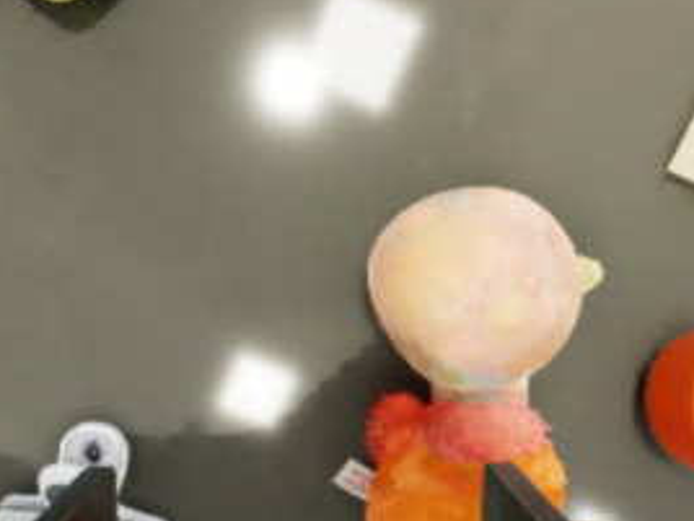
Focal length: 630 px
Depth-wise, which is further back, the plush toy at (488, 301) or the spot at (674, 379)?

the spot at (674, 379)

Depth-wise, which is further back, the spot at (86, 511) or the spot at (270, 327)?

the spot at (270, 327)

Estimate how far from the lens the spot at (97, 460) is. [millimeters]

293 mm

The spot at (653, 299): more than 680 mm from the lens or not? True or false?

false

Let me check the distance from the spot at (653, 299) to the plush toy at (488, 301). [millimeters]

130 mm

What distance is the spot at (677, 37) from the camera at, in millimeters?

315 mm

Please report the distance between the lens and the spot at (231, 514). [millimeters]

314 mm

